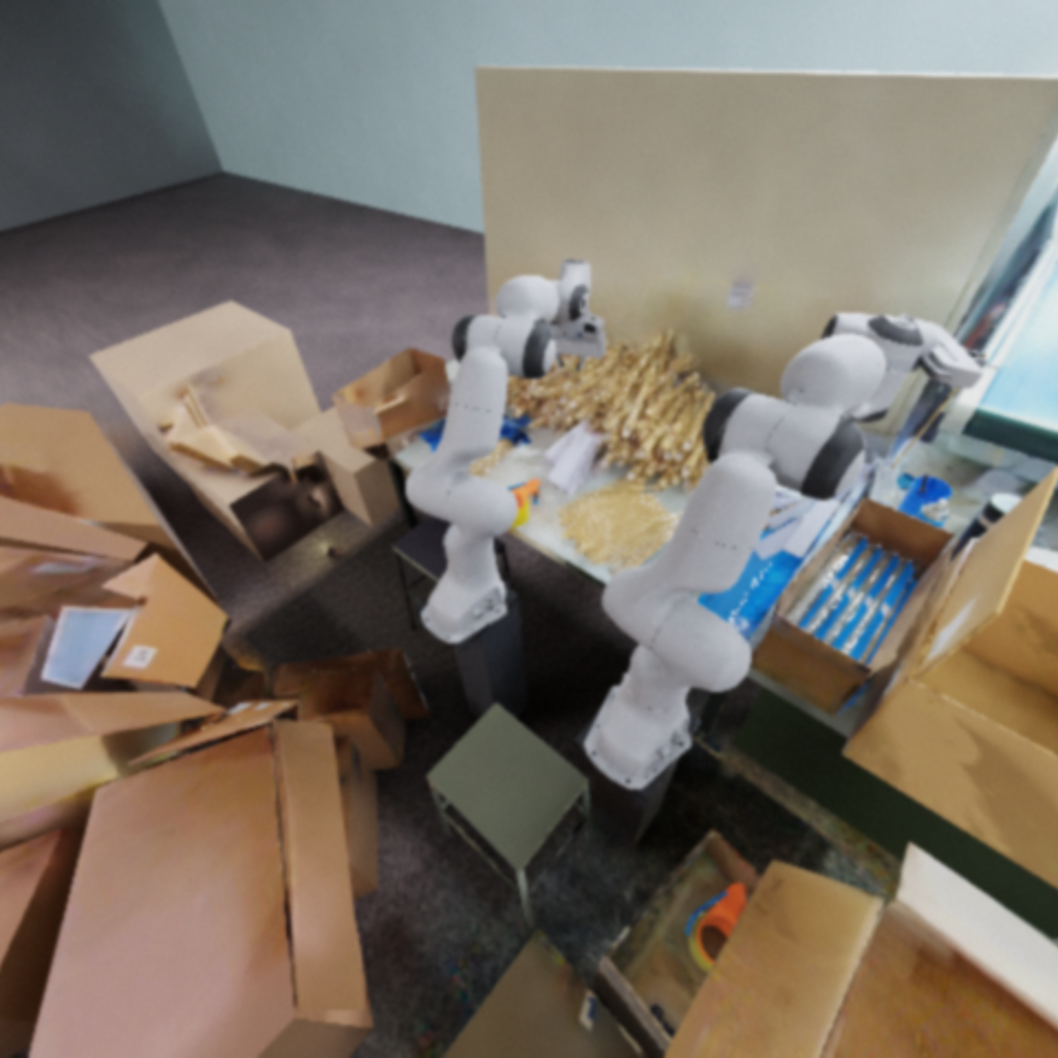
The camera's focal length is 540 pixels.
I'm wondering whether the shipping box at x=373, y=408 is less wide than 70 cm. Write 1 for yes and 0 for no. 1
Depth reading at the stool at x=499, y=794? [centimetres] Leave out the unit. 118.6
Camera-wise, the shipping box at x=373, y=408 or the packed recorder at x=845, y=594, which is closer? packed recorder
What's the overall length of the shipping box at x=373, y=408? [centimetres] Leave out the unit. 40.3
